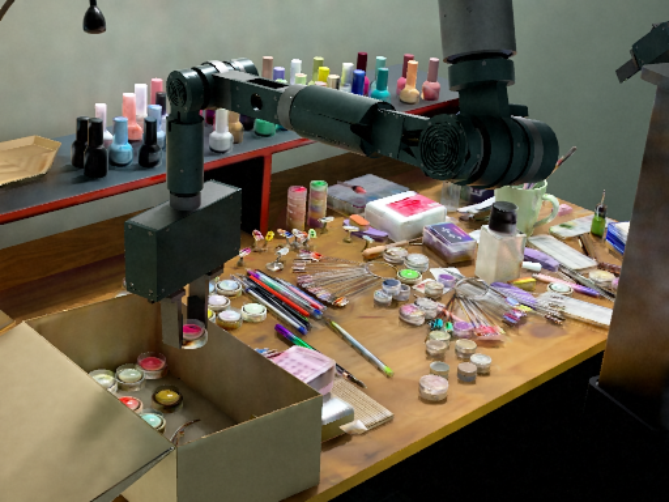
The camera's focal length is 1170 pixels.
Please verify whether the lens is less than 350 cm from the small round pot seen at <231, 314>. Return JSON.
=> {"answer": true}
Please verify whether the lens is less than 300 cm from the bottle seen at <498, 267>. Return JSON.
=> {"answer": true}
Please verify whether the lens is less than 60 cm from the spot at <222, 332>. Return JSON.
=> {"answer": false}
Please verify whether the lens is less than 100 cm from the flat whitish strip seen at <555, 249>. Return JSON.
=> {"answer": false}
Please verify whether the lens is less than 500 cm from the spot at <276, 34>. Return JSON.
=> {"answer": true}
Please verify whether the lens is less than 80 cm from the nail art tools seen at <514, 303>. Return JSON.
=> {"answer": false}
